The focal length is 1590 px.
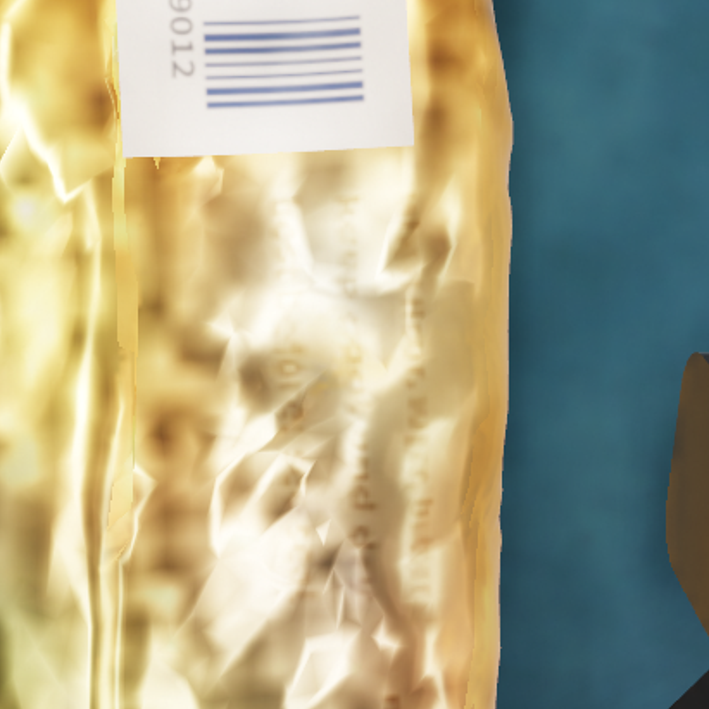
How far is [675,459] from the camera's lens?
0.15 meters

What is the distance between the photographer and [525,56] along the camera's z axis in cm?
18.3

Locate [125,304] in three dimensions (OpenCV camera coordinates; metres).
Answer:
(-0.019, -0.004, 0.131)

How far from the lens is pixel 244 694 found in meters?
0.13

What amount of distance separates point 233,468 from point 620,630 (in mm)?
72

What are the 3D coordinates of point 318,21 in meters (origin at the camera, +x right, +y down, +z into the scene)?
(-0.003, -0.029, 0.138)

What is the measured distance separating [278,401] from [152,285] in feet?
0.05

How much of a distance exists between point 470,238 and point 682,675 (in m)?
0.07

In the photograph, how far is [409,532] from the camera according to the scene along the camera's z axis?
133mm

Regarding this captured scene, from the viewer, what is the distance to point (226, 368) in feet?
0.44

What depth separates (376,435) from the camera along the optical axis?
0.13 metres

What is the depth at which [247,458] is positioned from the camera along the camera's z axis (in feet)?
0.43

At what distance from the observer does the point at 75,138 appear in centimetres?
13.3

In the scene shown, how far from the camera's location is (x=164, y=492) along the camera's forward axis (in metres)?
0.13

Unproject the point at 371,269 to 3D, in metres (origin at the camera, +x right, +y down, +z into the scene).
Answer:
(0.001, -0.007, 0.136)
